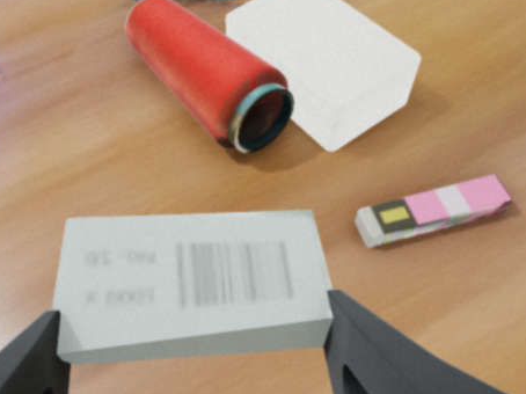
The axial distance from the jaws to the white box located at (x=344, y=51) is 21 cm.
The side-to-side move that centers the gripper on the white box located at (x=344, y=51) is 9 cm to the right.
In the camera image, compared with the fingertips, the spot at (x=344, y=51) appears higher.
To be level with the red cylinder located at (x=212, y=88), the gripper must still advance 19 cm.
